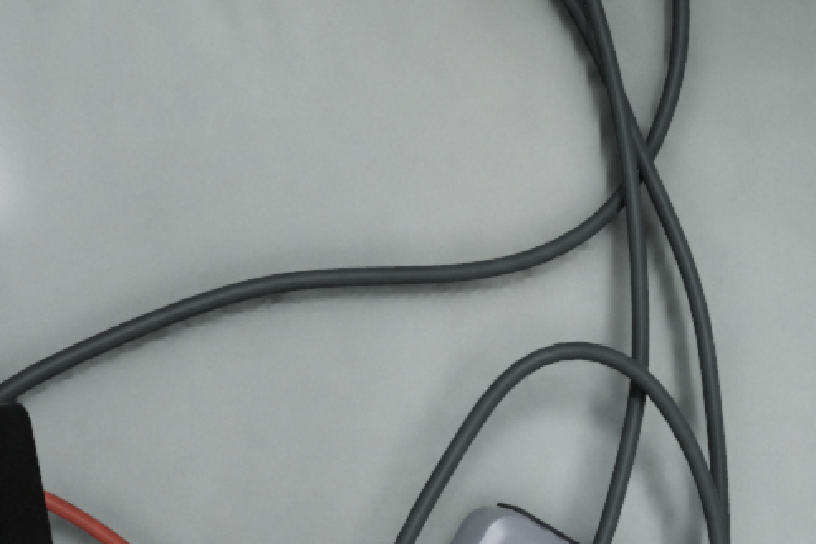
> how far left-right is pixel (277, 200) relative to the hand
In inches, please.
left: 3.4
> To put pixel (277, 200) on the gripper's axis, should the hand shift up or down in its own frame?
down
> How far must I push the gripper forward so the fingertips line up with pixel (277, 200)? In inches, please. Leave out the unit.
9.1
